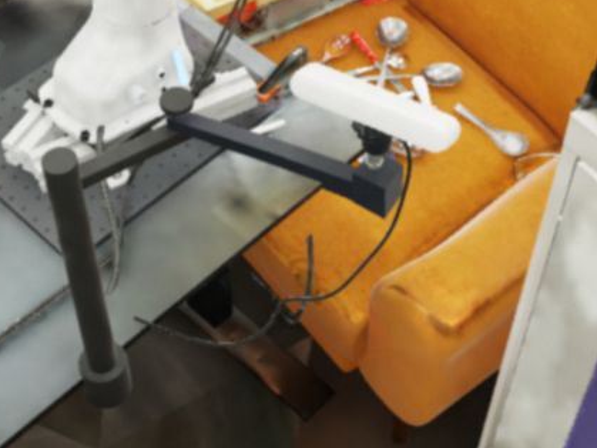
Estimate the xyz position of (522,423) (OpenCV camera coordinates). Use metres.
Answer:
(0.347, 0.307, 1.926)

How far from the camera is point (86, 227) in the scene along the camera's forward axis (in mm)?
1323

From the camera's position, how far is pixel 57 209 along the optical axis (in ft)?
4.209

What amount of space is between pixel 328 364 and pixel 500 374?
0.584m

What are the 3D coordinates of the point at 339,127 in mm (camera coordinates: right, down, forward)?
(61, -141, 1803)

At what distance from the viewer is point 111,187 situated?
5.627 feet

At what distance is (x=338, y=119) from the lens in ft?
5.946

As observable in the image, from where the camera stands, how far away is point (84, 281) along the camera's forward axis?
1391 millimetres

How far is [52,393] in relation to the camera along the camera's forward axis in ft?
5.089

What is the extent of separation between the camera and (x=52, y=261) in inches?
65.48

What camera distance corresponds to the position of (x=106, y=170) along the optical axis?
128.2cm

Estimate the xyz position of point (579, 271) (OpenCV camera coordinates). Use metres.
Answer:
(0.358, 0.061, 1.567)

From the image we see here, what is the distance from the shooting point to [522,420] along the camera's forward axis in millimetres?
1921
